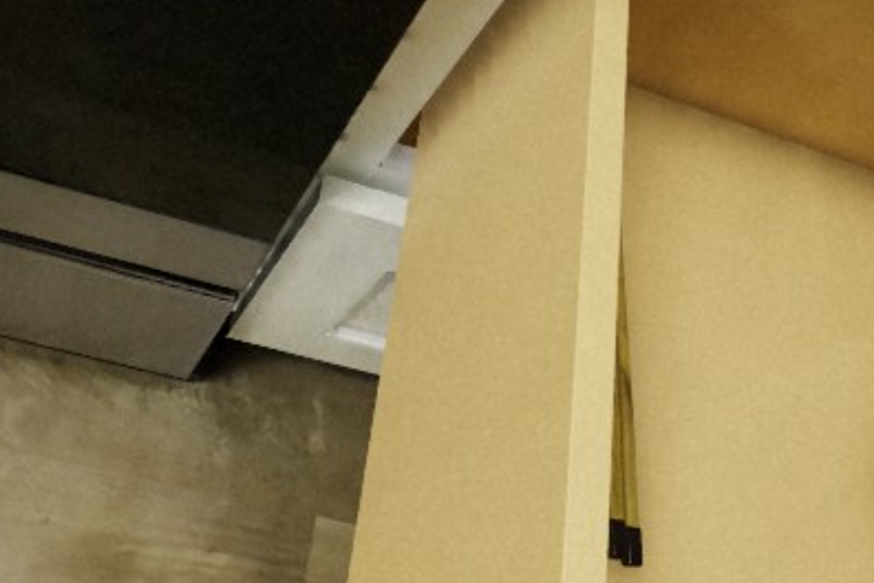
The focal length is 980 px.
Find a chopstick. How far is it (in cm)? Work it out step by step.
Location: (623, 372)
Edges: (625, 298), (631, 567)
Size in the image = √((631 - 625)² + (567 - 298)²) = 269 px
True size ≈ 13.3 cm
Depth = focal length · true size / size in the image = 980 · 13.3 / 269 = 48.5 cm
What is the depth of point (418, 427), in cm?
40.7
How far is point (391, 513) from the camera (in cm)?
40.7
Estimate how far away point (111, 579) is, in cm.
81.1
